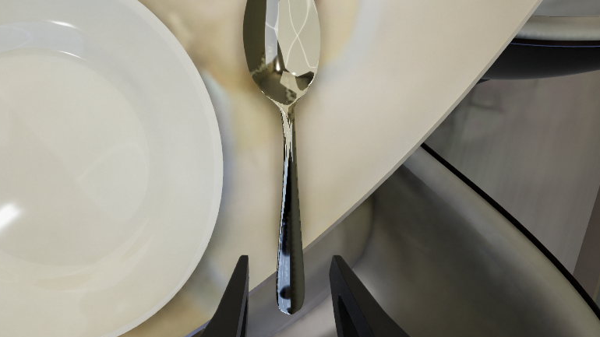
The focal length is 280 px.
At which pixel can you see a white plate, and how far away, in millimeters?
(107,132), 144 millimeters

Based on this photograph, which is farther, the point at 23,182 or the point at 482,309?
the point at 482,309

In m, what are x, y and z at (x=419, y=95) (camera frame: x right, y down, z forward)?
(0.066, -0.042, 0.172)

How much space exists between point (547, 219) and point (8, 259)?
53.60 inches

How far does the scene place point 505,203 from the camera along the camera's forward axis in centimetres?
105.4

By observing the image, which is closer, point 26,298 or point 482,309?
point 26,298

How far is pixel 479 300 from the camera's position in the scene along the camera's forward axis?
0.34 metres

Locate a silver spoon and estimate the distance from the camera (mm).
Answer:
[275,38], 155 mm

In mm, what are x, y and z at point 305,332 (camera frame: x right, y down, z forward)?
(4, 288, 509)

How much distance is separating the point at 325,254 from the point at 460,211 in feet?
0.83

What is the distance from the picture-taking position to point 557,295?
27.2 centimetres

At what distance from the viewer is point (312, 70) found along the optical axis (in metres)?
0.16

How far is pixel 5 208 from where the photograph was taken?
0.14 meters

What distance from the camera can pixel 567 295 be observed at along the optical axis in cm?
27.1

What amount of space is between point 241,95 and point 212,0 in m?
0.06

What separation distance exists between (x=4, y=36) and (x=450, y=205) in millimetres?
395

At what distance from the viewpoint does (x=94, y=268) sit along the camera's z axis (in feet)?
0.49

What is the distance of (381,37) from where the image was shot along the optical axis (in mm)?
165

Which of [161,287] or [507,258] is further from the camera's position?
[507,258]
